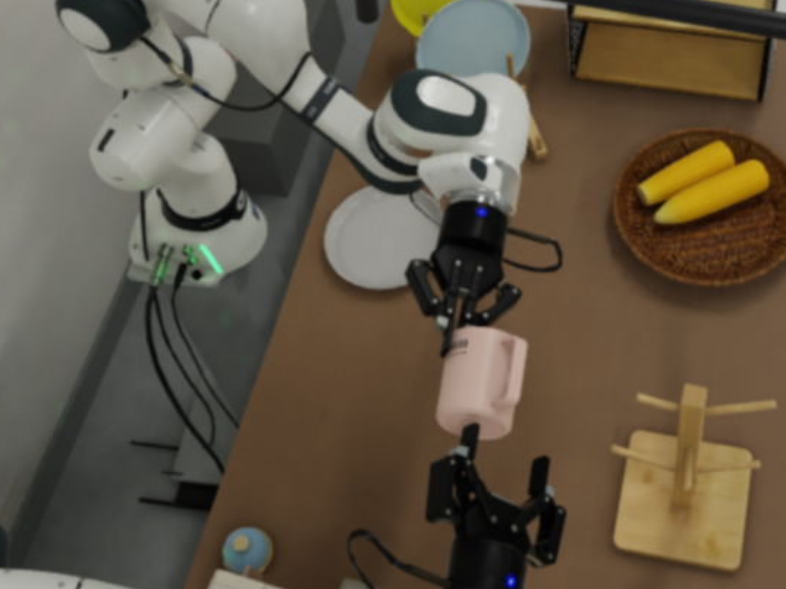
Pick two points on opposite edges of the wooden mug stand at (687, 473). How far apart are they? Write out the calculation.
Physical size ≈ 16.1 cm
Endpoints: (626, 461), (748, 485)
Size in pixels = √((748 − 626)² + (485 − 461)²) = 124 px
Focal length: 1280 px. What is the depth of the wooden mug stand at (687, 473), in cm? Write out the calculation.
Depth = focal length × physical size / size in pixels = 1280 × 16.1 / 124 = 166.2 cm
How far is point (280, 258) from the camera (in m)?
2.83
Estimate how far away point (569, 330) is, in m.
1.82
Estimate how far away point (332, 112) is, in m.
1.53
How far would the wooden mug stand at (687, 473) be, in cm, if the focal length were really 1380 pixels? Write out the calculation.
Depth = focal length × physical size / size in pixels = 1380 × 16.1 / 124 = 179.2 cm
